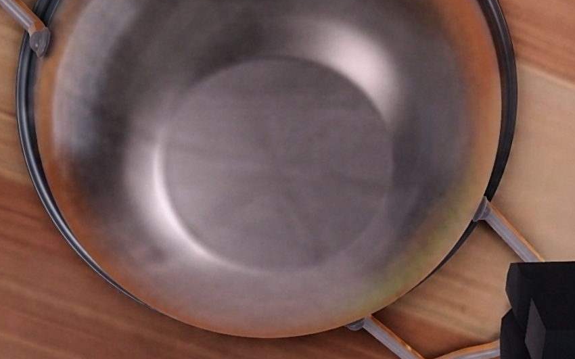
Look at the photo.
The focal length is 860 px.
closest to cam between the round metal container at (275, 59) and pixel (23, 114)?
round metal container at (275, 59)
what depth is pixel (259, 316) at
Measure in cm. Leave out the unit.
15.8
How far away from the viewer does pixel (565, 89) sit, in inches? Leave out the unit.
6.8
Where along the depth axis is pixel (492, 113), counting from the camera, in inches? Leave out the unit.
6.1
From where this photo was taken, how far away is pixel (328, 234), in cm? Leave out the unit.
14.8
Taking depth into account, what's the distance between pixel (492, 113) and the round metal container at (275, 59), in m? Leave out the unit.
0.044
